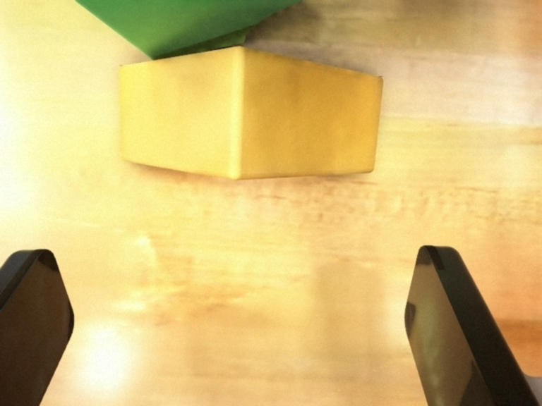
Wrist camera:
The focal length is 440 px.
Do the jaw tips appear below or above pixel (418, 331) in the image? above
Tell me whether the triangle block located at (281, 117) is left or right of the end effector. right
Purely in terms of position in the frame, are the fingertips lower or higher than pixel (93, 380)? higher
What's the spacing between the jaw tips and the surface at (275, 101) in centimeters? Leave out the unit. 6
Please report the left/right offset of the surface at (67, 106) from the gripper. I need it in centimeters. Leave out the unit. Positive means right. -7
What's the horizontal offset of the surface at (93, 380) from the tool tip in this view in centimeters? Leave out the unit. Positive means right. -7
